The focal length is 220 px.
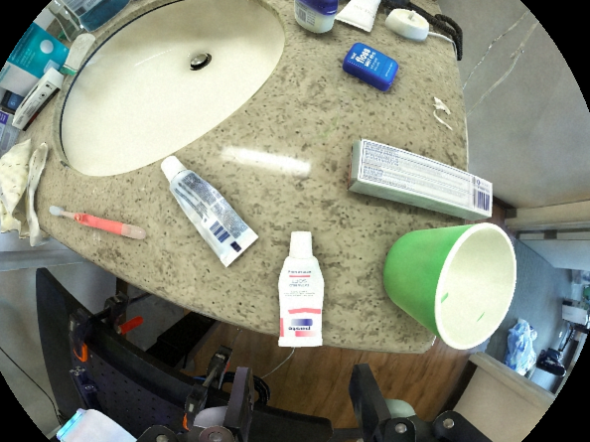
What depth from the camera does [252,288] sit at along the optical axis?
0.175 m

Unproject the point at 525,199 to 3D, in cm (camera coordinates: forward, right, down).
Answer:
(78.8, 134.5, -12.6)

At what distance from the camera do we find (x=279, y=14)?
0.193 meters

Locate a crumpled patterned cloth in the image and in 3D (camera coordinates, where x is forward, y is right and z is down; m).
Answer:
[35, 236], at (0.156, -0.368, 0.023)

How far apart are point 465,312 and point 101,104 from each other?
620 millimetres

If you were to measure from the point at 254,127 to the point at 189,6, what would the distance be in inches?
14.55

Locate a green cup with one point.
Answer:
(458, 280)

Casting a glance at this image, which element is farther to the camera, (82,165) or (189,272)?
(82,165)

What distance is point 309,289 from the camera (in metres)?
0.165

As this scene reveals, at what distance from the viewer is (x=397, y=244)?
0.163 meters

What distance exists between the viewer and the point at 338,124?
7.23 inches

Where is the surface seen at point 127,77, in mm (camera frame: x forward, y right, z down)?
(307, -352, -307)

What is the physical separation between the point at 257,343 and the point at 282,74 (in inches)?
44.39

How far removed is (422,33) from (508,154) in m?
0.778

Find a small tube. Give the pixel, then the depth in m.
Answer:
(215, 230), 0.168 m

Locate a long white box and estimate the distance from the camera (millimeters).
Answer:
(474, 203), 151 millimeters

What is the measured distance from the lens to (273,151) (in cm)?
18.2

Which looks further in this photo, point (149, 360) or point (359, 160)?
point (149, 360)

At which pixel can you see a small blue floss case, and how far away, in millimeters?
(385, 70), 172 millimeters

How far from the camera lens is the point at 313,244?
178 millimetres

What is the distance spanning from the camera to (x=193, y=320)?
0.509m

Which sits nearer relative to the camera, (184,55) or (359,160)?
(359,160)
